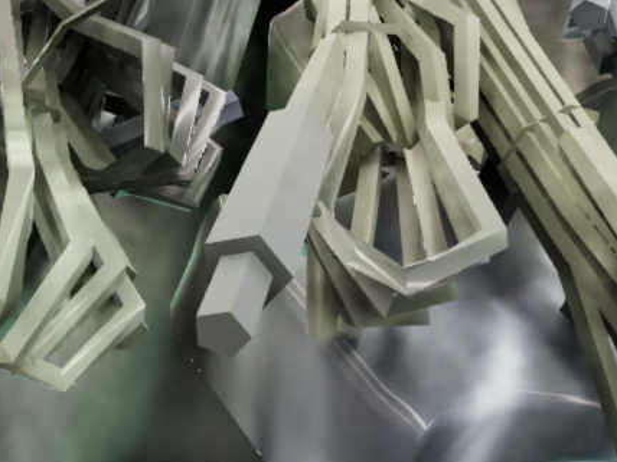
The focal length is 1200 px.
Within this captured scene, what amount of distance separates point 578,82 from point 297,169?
0.107m

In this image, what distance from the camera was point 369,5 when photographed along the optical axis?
0.526 feet

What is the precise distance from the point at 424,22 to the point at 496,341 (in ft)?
0.148

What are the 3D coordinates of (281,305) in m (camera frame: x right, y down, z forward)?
(-0.003, 0.009, 0.142)

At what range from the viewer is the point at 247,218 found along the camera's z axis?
0.111m

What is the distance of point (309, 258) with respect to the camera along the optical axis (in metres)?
0.126

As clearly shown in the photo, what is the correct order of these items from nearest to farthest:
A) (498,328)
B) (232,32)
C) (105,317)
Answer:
(105,317), (498,328), (232,32)

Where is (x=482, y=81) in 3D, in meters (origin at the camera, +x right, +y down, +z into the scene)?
(0.022, -0.019, 0.155)

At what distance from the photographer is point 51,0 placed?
0.170 m

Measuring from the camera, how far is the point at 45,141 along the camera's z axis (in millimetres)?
149

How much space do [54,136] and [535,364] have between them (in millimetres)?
68

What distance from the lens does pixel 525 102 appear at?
5.92 inches

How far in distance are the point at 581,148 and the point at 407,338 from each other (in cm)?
3.1

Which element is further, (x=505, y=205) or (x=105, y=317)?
(x=505, y=205)

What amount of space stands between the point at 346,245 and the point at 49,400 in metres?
0.085

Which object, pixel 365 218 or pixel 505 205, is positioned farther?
pixel 505 205

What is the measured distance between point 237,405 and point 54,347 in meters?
0.030

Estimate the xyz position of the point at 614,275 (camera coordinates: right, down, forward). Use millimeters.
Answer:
(35, 5, 139)

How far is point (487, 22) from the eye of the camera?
15.7 cm

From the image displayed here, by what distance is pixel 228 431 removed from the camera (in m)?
0.189

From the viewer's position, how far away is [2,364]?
4.95 inches

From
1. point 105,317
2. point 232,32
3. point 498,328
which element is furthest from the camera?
point 232,32
